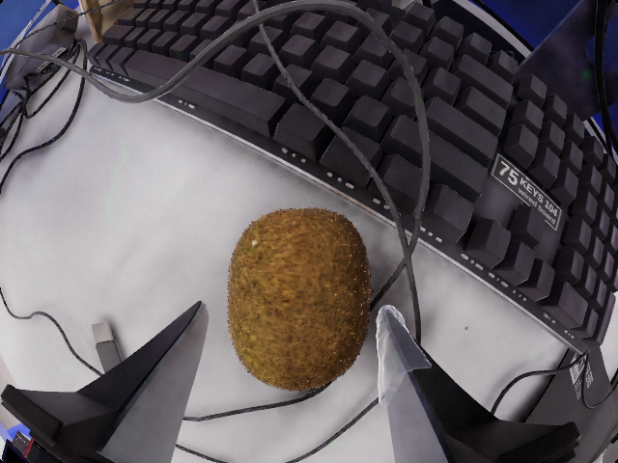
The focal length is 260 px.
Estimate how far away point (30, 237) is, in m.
0.133
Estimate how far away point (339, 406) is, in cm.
12.2
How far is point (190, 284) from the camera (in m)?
0.130
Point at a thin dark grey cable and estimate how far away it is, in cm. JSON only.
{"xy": [422, 199], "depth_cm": 7.9}
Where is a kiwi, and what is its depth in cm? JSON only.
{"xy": [319, 272], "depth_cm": 7.9}
